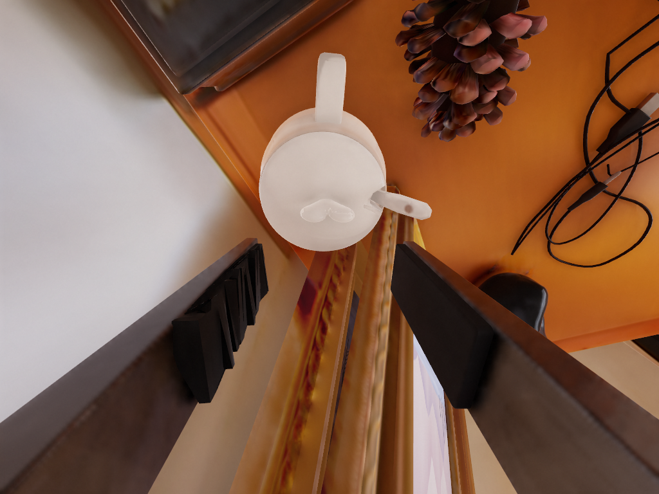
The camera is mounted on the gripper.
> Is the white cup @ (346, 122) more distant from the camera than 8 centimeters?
Yes.
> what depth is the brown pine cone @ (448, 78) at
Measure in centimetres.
12.2
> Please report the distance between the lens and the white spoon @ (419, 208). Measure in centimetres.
11.8
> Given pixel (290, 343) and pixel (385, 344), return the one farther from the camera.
pixel (290, 343)
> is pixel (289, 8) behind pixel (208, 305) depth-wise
Yes.
